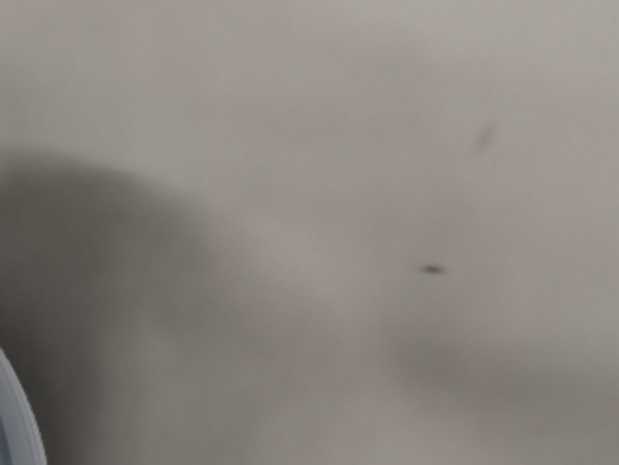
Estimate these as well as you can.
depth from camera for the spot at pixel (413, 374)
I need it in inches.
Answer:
Close to 6.9 in.
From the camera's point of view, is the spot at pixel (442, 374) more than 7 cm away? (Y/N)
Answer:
Y
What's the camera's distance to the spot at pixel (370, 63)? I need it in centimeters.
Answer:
I'd say 18.6 cm.
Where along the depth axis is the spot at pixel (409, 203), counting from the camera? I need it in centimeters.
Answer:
Estimated at 18.0 cm.
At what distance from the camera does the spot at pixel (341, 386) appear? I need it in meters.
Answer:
Somewhere near 0.176 m.
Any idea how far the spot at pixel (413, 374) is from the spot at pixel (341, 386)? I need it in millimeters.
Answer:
It's about 15 mm.
